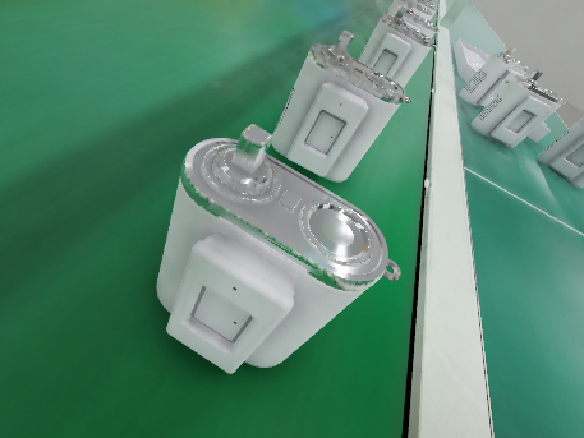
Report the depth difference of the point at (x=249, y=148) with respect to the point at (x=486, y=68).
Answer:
-48.6 centimetres
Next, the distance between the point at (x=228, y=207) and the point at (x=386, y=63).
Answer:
41.4 centimetres
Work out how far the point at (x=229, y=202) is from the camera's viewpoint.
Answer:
9.4 centimetres
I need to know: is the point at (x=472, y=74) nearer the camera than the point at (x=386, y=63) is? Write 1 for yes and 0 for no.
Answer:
0
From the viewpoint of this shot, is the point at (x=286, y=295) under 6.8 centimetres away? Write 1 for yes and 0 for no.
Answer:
0
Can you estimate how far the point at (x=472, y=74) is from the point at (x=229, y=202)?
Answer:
79.2 centimetres
